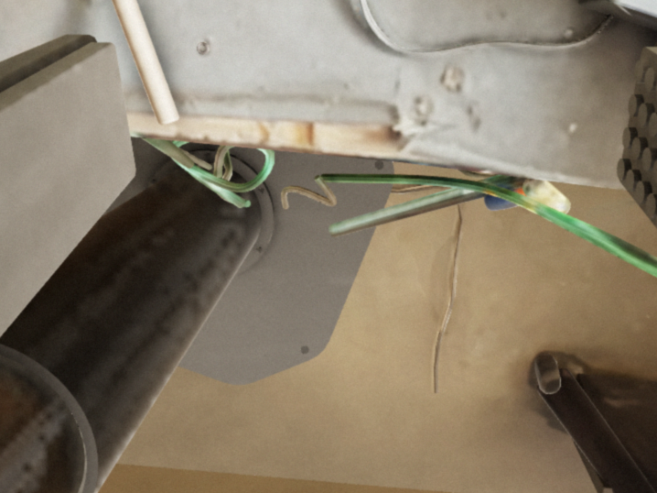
1. Who is nearer to the camera, the spot at (360, 187) or the spot at (530, 70)?
The spot at (530, 70) sits closer.
2. From where the camera sits, does the thin rod at (151, 66) lie nearer than the spot at (260, 300)? (Y/N)
Y
3. The spot at (584, 433) or the spot at (220, 68), which one's closer?
That's the spot at (220, 68).
4. Which one is less deep in the scene, the spot at (486, 58) or the spot at (139, 318)?
Going with the spot at (486, 58).
5. Measure the thin rod at (151, 66) to the spot at (530, 70), straight line.
Approximately 0.145 metres.
